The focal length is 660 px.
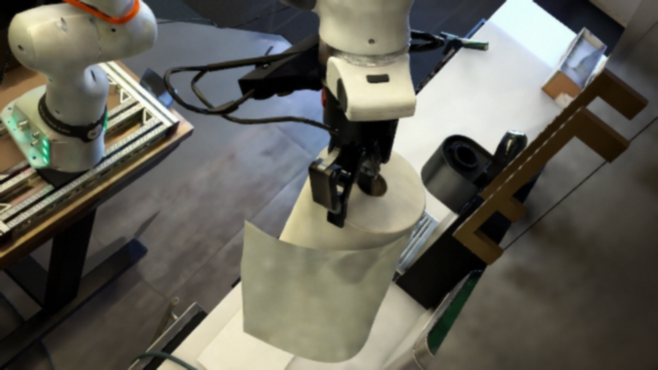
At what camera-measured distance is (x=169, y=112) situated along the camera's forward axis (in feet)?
5.197

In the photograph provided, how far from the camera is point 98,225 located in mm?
2248

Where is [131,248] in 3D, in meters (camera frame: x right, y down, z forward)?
(-0.637, 0.204, 2.131)

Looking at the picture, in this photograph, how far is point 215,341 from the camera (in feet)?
4.075

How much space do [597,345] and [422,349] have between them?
2.803ft

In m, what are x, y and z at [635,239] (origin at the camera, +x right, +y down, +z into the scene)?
(0.190, 0.034, 0.409)

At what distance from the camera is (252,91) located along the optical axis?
0.654m

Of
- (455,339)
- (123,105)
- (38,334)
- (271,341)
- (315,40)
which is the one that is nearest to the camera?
(455,339)

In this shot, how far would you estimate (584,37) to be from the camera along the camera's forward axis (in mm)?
2344

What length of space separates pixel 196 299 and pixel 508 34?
1402 millimetres

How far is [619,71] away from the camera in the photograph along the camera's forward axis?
3.153 feet

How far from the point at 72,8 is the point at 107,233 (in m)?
1.257

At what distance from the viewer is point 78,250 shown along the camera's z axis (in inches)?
66.98

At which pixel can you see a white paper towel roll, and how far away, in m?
(294, 308), 0.865 m

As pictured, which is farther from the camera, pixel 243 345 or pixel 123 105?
pixel 123 105

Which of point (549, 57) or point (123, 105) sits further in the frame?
point (549, 57)

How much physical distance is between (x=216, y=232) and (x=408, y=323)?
1143 mm

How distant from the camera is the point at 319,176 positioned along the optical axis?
2.209ft

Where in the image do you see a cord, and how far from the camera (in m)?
[157, 354], 1.184 m

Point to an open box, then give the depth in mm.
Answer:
(575, 54), 2252 mm
